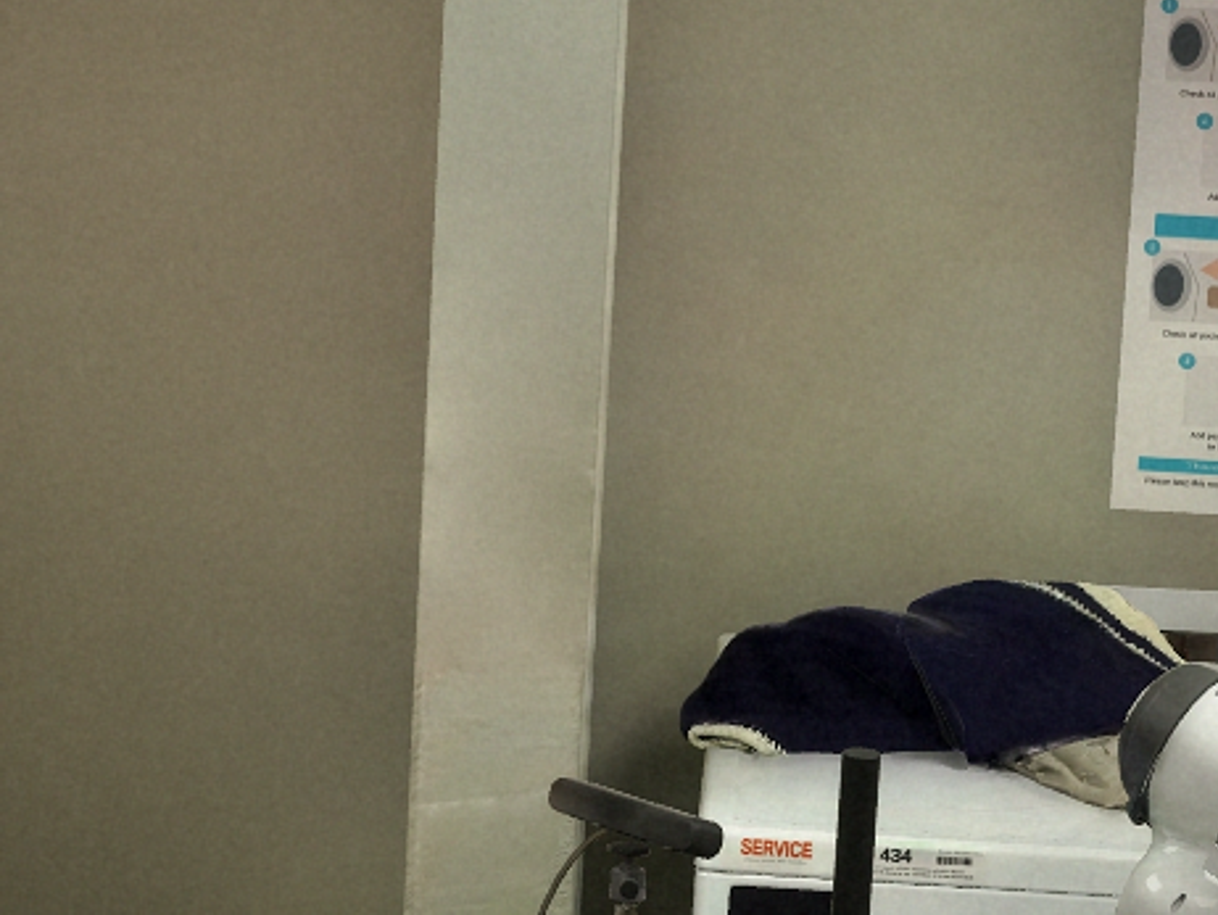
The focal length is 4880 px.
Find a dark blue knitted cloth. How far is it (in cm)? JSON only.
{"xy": [813, 681], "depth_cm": 443.7}
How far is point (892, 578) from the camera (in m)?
4.935
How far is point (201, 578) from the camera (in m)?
4.954
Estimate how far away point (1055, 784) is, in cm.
434.7
